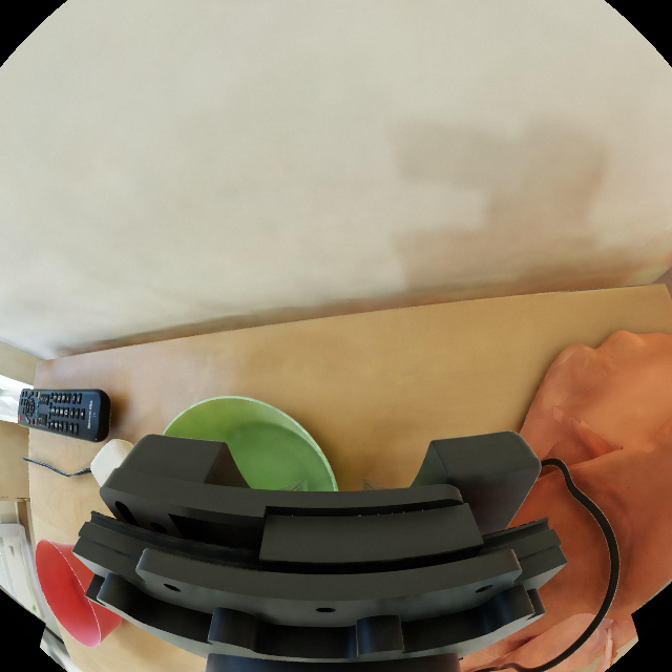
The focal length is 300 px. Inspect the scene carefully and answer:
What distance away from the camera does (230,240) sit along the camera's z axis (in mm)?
163

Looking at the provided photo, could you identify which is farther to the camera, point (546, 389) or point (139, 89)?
point (546, 389)

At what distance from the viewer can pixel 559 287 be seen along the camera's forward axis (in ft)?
0.812

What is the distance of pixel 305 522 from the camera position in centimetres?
3.4

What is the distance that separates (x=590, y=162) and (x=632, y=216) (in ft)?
0.314

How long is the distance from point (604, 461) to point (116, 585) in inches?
6.31

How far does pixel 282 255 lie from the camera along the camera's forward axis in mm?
184

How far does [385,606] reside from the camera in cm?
2.4

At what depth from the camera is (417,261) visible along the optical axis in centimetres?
20.2

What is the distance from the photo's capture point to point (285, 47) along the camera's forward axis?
66mm

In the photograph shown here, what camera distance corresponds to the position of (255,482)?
7.04 inches

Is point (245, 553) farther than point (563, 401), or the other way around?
point (563, 401)

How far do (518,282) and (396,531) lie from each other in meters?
0.272

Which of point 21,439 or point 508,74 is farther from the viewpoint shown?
point 21,439

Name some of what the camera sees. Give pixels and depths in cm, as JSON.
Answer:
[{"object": "black power cord", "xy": [603, 526], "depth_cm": 6.5}, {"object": "black remote", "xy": [68, 412], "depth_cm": 19.8}]

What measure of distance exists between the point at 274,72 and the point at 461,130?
0.082m

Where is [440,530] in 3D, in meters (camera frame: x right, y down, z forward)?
(0.014, 0.026, 0.032)

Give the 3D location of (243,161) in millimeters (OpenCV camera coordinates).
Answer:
(-42, -78, 112)
